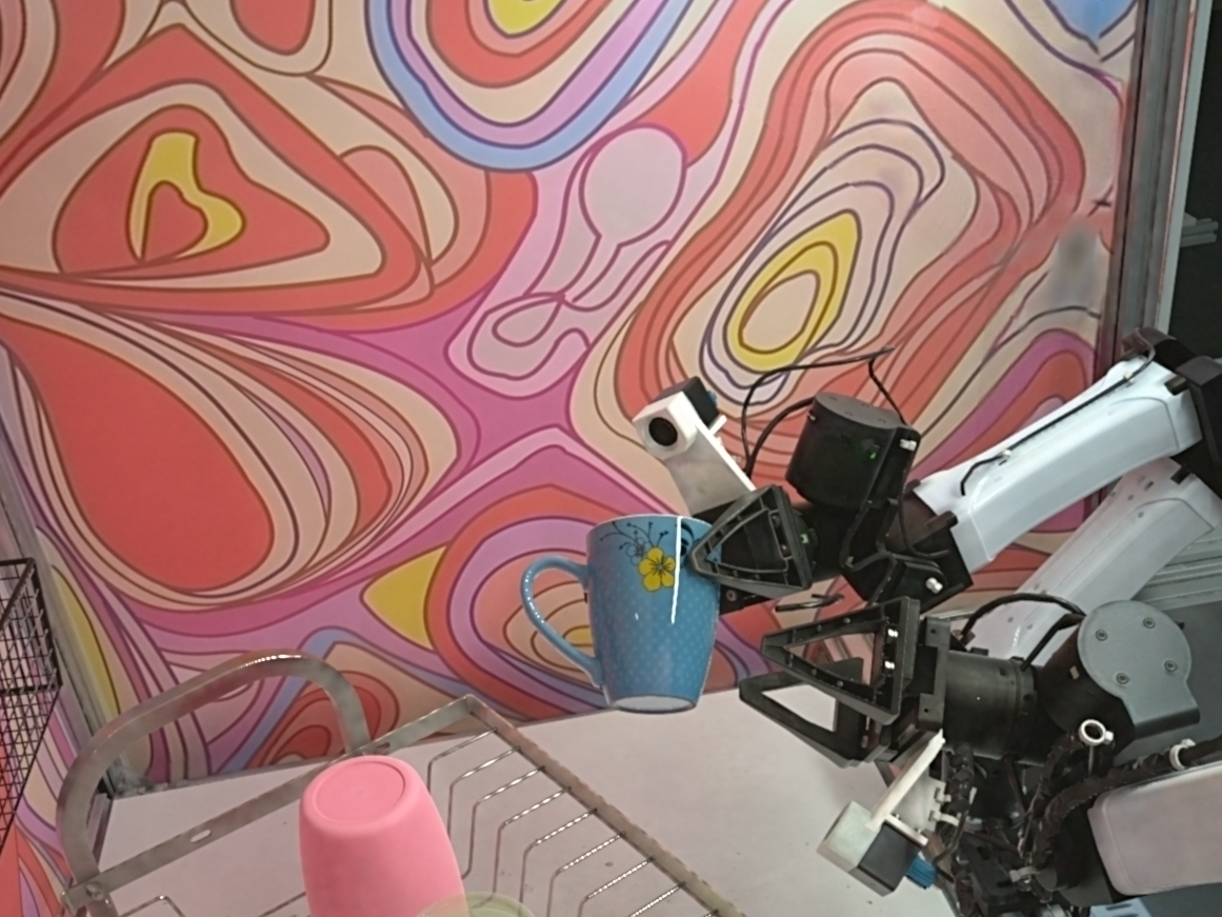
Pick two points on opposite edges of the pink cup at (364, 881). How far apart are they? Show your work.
Real size ≈ 7.3 cm
Opposite edges: (306, 897), (454, 857)
Size in the image = √((454 − 306)² + (897 − 857)²) = 153 px
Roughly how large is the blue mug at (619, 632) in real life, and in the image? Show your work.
Real size ≈ 11.4 cm
Opposite edges: (619, 517), (619, 711)
Size in the image = 711 − 517 = 194 px
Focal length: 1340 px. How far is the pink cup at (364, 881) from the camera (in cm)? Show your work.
Distance from the camera = focal length × real size / size in the image = 1340 × 7.3 / 153 = 63.9 cm
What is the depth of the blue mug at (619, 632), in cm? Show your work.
Distance from the camera = focal length × real size / size in the image = 1340 × 11.4 / 194 = 78.7 cm
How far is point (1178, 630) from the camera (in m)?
0.68
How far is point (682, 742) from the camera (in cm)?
123.6
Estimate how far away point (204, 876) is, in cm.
116.6
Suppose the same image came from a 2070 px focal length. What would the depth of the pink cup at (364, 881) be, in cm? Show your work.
Distance from the camera = focal length × real size / size in the image = 2070 × 7.3 / 153 = 98.8 cm
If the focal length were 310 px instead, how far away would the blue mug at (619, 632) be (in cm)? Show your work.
Distance from the camera = focal length × real size / size in the image = 310 × 11.4 / 194 = 18.2 cm
